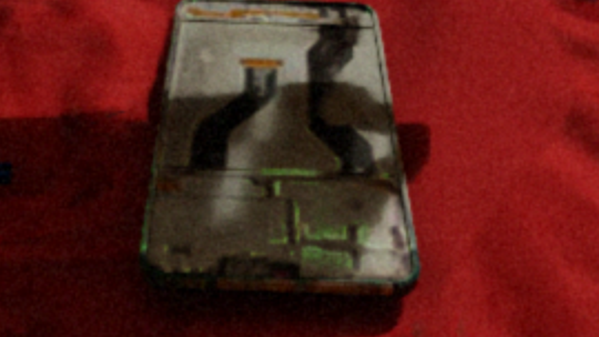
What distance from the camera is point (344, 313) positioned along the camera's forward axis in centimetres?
25.5

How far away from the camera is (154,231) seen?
0.854 feet

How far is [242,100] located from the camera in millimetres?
312

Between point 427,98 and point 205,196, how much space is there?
0.086 m

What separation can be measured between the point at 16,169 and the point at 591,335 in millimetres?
163

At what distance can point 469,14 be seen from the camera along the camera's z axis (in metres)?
0.349

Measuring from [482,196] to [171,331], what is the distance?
9.7 cm

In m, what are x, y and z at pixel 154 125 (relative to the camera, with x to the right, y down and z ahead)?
(-0.045, -0.013, 0.310)

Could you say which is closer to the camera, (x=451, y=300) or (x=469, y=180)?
(x=451, y=300)

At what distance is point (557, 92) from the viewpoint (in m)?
0.320

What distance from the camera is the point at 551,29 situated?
34.3cm

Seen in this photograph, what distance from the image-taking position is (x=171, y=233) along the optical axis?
260 mm

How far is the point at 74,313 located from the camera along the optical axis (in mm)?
250

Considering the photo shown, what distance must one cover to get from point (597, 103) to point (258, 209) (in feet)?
0.384

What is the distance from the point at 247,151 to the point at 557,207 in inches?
3.49

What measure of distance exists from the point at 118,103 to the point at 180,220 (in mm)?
67

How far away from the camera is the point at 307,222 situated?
10.53 inches

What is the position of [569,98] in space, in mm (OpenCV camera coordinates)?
(83, -21, 318)

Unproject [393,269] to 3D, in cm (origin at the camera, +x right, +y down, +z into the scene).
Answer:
(2.4, 2.6, 25.5)
